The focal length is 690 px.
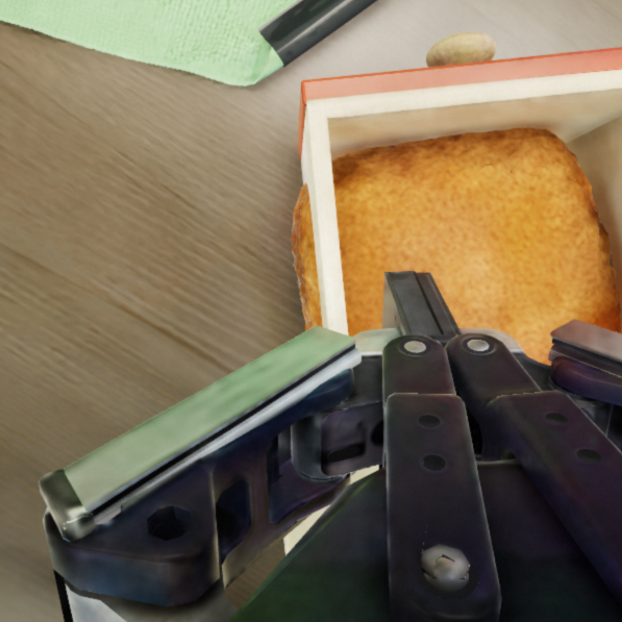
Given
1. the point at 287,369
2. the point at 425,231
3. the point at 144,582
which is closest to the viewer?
the point at 144,582

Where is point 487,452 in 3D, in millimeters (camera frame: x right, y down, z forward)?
(29, 23, 113)

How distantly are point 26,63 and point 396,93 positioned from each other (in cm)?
16.6

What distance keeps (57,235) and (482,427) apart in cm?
21.7

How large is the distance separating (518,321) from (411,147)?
6.7 centimetres

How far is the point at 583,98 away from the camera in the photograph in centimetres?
19.9

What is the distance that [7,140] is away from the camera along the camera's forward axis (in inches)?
10.84

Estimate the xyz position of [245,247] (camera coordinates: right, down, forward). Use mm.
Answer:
(-27, -26, 282)

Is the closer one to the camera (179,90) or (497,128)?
(497,128)

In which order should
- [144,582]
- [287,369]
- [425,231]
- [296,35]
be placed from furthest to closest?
[296,35] → [425,231] → [287,369] → [144,582]

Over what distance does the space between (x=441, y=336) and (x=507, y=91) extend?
89 mm

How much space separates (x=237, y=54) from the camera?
0.272m

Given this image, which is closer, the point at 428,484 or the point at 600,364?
the point at 428,484

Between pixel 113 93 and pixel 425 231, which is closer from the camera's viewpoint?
pixel 425 231

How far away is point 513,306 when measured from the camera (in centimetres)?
22.4

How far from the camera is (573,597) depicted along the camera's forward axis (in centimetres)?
8.0

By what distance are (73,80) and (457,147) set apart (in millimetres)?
157

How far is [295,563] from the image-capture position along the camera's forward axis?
0.086 meters

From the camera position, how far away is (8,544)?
0.287 meters

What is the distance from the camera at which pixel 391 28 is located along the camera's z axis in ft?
0.910

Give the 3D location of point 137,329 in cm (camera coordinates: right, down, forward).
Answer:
(-7.2, 0.8, 28.3)

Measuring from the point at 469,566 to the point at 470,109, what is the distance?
0.151 m

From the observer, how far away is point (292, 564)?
8.6 centimetres
